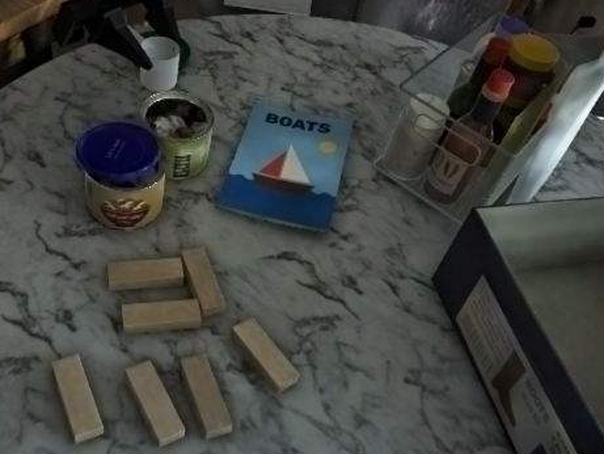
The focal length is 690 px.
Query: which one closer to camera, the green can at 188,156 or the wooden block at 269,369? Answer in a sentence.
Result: The green can at 188,156 and the wooden block at 269,369 differ in depth, and the closer of them is the wooden block.
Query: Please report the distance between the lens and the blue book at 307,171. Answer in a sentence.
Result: From the lens, the blue book at 307,171 is about 83.1 cm away.
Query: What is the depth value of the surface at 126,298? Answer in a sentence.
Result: The surface at 126,298 lies at roughly 68.0 cm from the camera.
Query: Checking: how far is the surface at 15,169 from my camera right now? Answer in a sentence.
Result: Relative to the camera, the surface at 15,169 sits at a depth of 75.5 cm.
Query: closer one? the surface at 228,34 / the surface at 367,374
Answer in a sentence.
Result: Of the two, the surface at 228,34 and the surface at 367,374, the one nearest the camera is the surface at 367,374.
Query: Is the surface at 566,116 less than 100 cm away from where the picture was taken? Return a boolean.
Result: True
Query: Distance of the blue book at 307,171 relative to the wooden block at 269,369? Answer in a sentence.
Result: The distance separating the wooden block at 269,369 and the blue book at 307,171 is roughly 27.4 cm.
